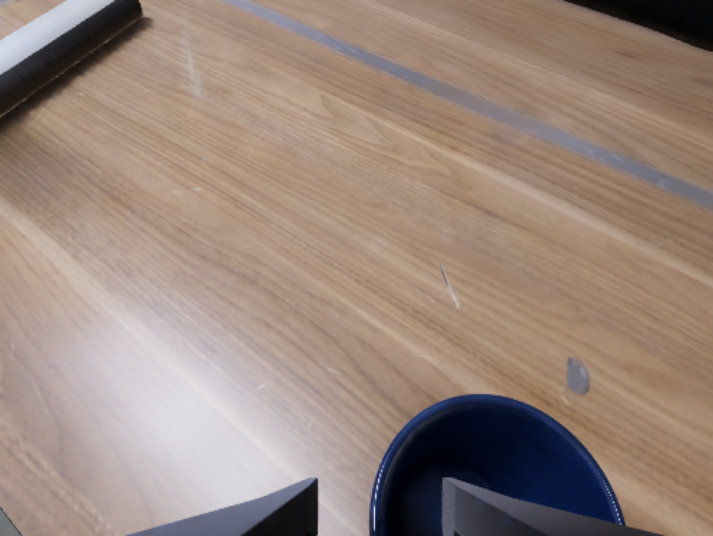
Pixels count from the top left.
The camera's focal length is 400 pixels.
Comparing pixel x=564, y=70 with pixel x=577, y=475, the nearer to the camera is pixel x=577, y=475.
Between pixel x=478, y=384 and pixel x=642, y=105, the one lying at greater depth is pixel x=642, y=105.
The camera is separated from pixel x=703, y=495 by 22 cm.
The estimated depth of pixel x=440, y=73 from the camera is 44 cm.
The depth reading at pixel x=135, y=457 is 24 cm.
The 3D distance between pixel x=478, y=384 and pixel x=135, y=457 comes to 21 cm.
